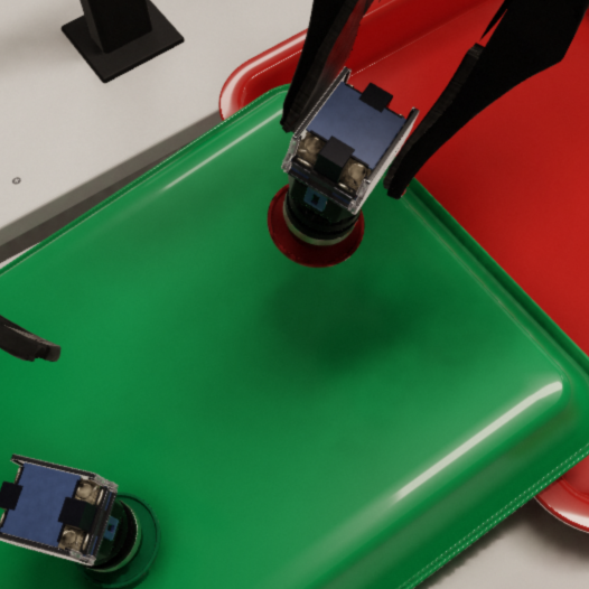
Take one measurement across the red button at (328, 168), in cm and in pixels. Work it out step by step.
True size ≈ 2.9 cm
Edges: (287, 150), (373, 188)
Size in pixels = sqrt((373 - 287)^2 + (188 - 150)^2) = 94 px
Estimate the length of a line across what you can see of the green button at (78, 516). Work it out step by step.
True size ≈ 2.9 cm
Edges: (60, 557), (98, 474)
Size in pixels = sqrt((98 - 60)^2 + (557 - 474)^2) = 91 px
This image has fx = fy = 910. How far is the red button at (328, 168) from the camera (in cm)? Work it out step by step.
Depth = focal length * true size / size in pixels = 910 * 2.9 / 94 = 28.1 cm
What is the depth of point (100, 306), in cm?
42.7
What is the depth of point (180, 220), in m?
0.441
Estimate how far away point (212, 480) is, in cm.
37.9
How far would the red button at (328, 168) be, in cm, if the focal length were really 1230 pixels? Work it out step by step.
Depth = focal length * true size / size in pixels = 1230 * 2.9 / 94 = 37.9 cm
